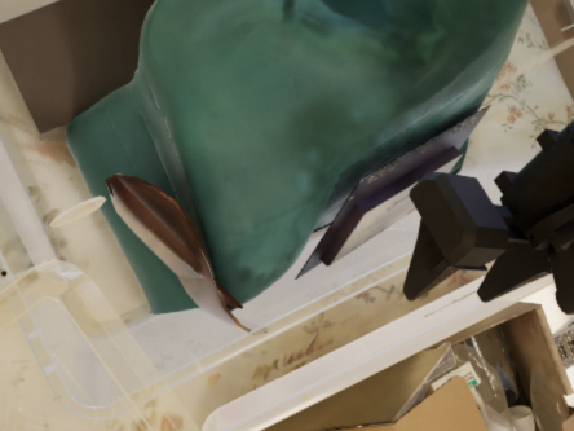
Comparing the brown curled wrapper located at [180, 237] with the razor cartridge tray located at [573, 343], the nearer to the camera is the brown curled wrapper.
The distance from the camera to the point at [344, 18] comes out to 761 millimeters.
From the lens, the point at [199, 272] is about 796 millimeters away.
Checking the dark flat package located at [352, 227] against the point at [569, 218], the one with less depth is the point at [569, 218].
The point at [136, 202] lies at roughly 780 millimeters from the camera.
